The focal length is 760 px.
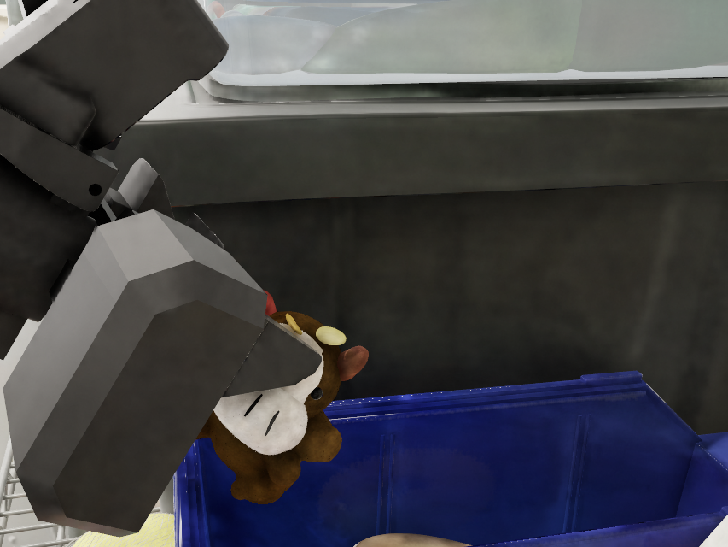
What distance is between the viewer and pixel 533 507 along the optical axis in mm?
470

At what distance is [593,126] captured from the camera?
0.403m

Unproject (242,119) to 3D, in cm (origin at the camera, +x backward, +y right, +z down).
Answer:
(-36.1, -5.8, -7.3)

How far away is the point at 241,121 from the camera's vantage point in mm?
361

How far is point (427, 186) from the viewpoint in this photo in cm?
38.4

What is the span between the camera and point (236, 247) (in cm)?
40.6

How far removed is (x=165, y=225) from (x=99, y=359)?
3.5 cm

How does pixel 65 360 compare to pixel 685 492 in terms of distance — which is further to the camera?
pixel 685 492

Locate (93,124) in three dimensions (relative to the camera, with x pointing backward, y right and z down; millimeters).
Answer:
(-191, -68, -38)

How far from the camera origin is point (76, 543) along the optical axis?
433 mm

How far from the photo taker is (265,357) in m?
0.239

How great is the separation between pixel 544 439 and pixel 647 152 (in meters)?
0.177

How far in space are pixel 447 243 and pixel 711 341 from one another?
8.30 inches

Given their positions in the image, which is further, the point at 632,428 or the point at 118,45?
the point at 632,428

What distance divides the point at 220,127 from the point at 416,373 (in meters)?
0.203

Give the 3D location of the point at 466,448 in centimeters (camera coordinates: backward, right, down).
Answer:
(-44.4, 6.0, 10.2)

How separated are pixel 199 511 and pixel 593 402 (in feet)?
0.799

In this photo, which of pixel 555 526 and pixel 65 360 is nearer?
pixel 65 360

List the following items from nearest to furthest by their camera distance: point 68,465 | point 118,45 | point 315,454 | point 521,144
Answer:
point 68,465 → point 118,45 → point 315,454 → point 521,144

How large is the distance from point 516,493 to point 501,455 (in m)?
0.030

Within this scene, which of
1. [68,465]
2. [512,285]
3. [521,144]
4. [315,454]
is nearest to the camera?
[68,465]

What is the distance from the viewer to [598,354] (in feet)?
1.654

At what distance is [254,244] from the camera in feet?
1.337
